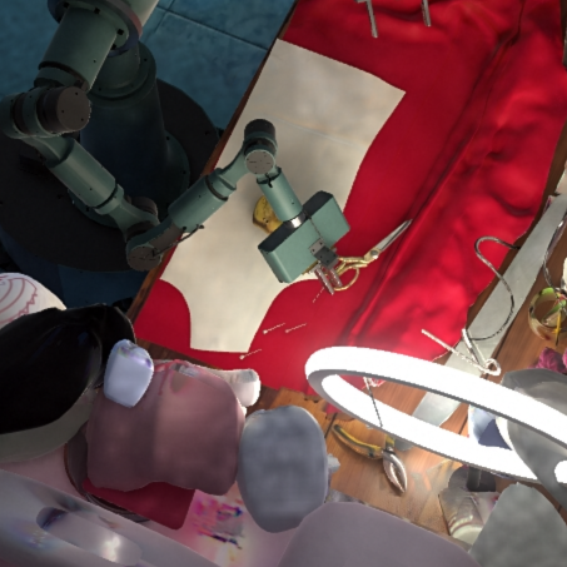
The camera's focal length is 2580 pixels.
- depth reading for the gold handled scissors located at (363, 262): 4.45 meters
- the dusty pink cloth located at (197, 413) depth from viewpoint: 4.03 meters
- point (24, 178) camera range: 5.24 meters
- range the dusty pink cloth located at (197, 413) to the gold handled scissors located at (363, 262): 0.56 meters
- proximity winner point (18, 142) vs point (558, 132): Point (558, 132)
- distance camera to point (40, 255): 5.16 meters
